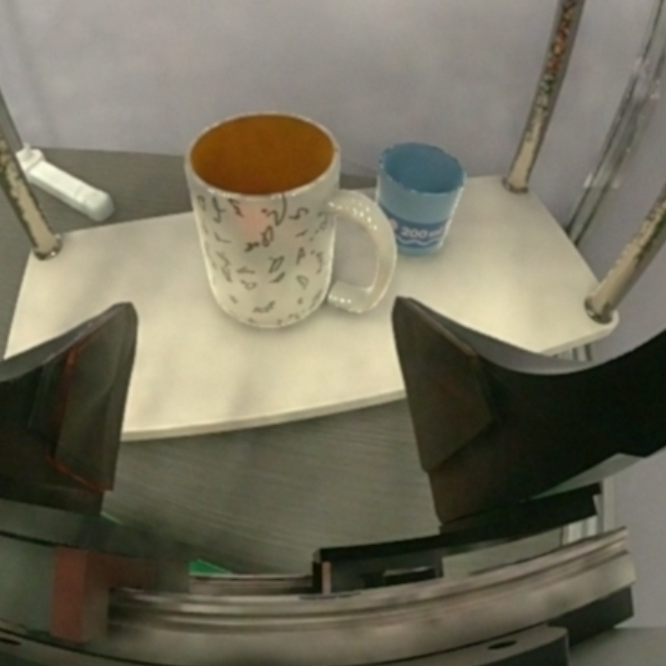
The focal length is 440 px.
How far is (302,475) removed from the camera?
0.32 meters

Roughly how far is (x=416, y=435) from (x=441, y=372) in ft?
0.11

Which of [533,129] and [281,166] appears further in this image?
[533,129]

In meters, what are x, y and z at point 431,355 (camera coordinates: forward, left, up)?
(0.115, -0.026, -0.007)

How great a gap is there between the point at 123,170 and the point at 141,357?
0.34 metres

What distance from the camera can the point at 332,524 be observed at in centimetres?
29.8

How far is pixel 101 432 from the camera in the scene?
4.39 inches

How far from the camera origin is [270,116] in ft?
0.81

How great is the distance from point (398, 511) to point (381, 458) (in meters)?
0.04

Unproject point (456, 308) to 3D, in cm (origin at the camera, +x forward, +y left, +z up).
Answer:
(32.5, -9.4, 1.6)

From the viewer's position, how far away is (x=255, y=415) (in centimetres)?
27.0

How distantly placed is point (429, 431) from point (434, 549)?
0.162 ft

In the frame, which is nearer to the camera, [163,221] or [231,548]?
[231,548]

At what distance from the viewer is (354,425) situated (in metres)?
0.34

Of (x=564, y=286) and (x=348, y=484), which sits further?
(x=564, y=286)

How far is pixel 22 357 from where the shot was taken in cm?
8.3

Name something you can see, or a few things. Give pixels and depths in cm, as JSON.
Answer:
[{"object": "white mug", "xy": [267, 199], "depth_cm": 20.3}, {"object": "blue cup", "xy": [424, 178], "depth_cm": 34.9}, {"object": "white shelf", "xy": [526, 299], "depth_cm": 33.4}]

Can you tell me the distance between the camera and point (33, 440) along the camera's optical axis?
0.08 meters
